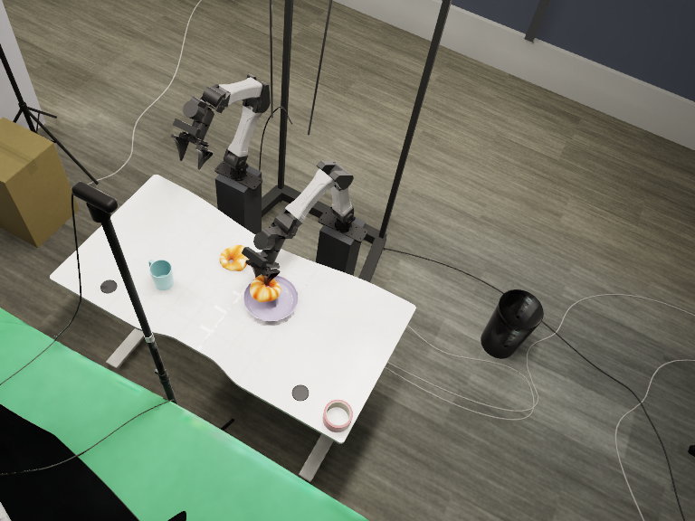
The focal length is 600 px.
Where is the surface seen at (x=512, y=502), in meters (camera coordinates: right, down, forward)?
(0.711, 1.042, 2.599)

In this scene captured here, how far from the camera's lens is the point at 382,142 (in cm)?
375.5

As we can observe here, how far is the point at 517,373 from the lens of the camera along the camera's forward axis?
295.6 cm

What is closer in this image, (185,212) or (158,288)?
(158,288)

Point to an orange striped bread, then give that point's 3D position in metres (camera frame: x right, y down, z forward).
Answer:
(267, 293), at (-0.281, 0.116, 2.118)

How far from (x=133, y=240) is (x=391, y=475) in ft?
4.76

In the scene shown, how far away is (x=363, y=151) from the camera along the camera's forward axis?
3.69m

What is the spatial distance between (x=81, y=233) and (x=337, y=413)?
1851 millimetres

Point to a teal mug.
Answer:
(164, 283)

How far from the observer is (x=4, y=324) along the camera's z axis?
1.92 metres

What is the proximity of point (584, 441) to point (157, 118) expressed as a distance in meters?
2.94

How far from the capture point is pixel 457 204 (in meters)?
3.54

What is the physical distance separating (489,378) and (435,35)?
1610 mm

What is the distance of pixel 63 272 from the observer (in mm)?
2179

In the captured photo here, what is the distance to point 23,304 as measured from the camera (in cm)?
284.7

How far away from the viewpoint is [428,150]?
376.4 centimetres

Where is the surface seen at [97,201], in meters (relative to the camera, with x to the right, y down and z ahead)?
(-0.452, -0.107, 1.090)

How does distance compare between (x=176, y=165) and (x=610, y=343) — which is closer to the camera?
(x=610, y=343)

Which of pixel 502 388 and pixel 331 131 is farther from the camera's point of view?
pixel 331 131
